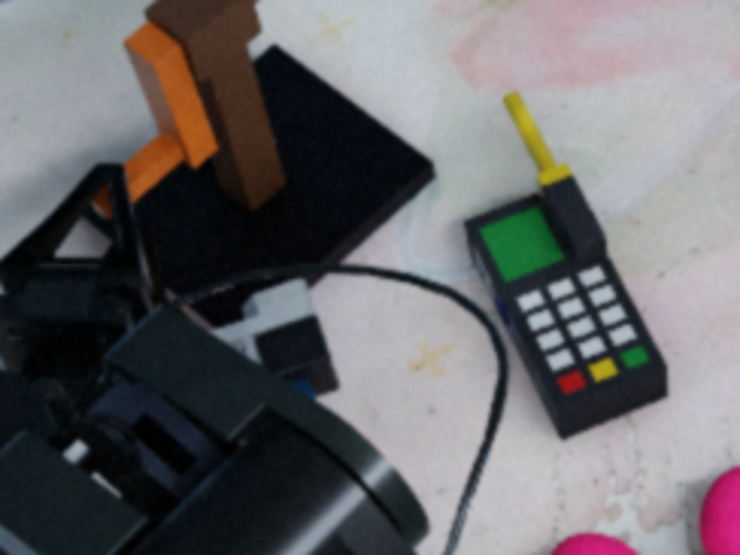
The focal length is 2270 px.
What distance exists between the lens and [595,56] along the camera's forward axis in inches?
47.13

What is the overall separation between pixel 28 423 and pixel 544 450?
0.270m

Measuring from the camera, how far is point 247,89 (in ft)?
3.569

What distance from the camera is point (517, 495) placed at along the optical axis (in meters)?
1.064

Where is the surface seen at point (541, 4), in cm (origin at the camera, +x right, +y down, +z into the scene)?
(9.2, -14.7, 122.1)

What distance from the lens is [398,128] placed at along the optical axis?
1.188 m

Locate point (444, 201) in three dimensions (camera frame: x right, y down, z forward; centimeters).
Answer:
(3.8, -3.9, 115.9)

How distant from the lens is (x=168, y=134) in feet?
3.574

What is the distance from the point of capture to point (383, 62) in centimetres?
121.3

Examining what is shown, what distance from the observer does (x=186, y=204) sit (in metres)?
1.162

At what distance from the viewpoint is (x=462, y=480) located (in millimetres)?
1072

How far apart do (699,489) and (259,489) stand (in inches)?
15.60

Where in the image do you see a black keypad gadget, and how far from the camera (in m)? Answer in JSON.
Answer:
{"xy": [544, 319], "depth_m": 1.077}
